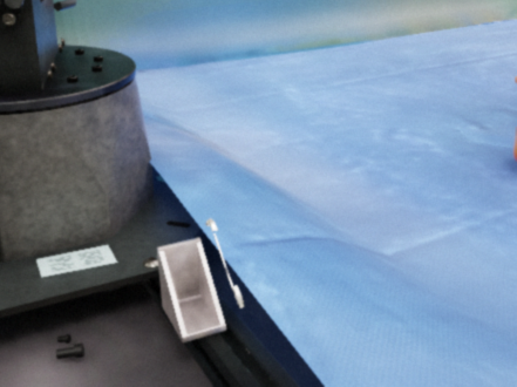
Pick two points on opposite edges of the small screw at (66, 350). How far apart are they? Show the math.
Actual span: about 1.2 cm
Edge pixels: (56, 351), (84, 349)
Span in pixels = sqrt((84 - 56)^2 + (351 - 349)^2) = 28 px
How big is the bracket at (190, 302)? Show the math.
Actual span: about 3.9 cm
Edge pixels: (173, 243), (200, 337)
Span in pixels = sqrt((200 - 173)^2 + (337 - 243)^2) = 98 px
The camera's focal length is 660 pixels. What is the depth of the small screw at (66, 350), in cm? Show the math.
Depth = focal length * actual span / span in pixels = 660 * 1.2 / 28 = 28.3 cm
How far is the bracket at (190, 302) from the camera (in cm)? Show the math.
Depth = focal length * actual span / span in pixels = 660 * 3.9 / 98 = 26.3 cm
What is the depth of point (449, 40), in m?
0.856
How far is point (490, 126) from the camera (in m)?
0.547
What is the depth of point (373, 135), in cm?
53.4
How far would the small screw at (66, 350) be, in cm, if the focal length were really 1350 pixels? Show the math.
Depth = focal length * actual span / span in pixels = 1350 * 1.2 / 28 = 57.9 cm
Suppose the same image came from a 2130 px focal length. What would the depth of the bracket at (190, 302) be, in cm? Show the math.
Depth = focal length * actual span / span in pixels = 2130 * 3.9 / 98 = 84.8 cm
